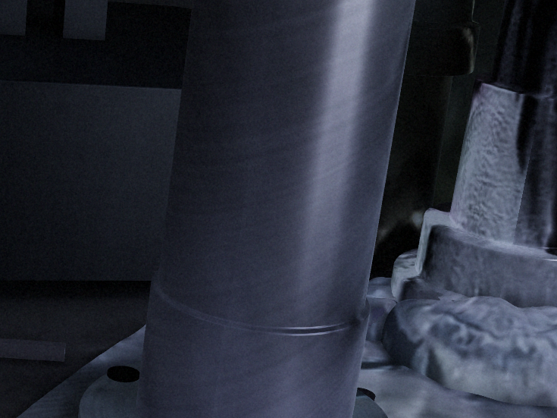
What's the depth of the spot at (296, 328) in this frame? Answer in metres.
Approximately 1.02 meters
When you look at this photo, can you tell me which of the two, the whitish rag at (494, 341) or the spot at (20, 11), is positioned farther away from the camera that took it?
The spot at (20, 11)
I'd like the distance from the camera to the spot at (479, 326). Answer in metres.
Approximately 1.32 meters
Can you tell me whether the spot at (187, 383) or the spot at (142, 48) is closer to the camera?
The spot at (187, 383)
